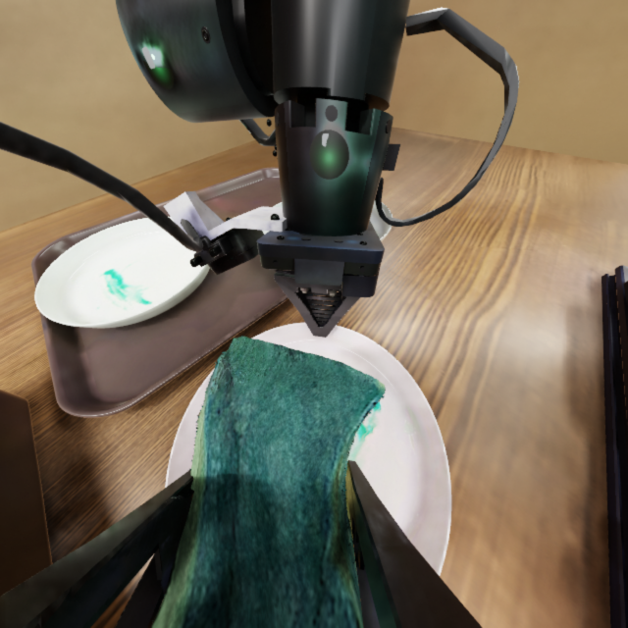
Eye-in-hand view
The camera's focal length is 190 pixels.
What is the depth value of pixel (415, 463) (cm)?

~13.9 centimeters

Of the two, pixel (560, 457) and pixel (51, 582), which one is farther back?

pixel (560, 457)

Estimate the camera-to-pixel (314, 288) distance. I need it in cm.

~13.7 centimeters

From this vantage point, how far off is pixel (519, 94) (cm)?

~45.3 centimeters

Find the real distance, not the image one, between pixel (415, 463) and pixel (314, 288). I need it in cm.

~14.4 centimeters

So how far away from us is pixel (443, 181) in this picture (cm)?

~40.0 centimeters

